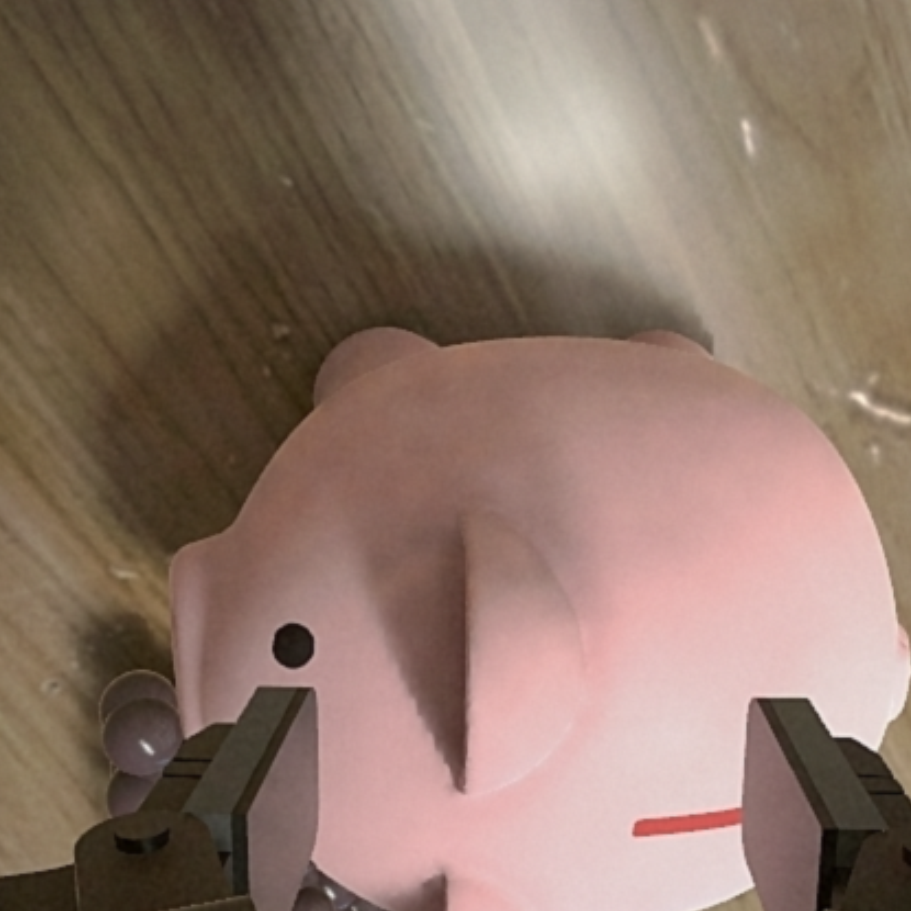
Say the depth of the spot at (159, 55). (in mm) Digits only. 244
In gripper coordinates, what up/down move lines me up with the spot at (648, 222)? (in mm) up 68
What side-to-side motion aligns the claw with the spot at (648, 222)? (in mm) right 27
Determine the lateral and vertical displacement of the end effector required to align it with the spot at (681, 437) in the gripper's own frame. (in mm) right 27, up 30
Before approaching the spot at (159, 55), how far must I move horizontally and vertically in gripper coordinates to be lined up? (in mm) left 75, up 101
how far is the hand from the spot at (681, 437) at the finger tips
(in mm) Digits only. 82
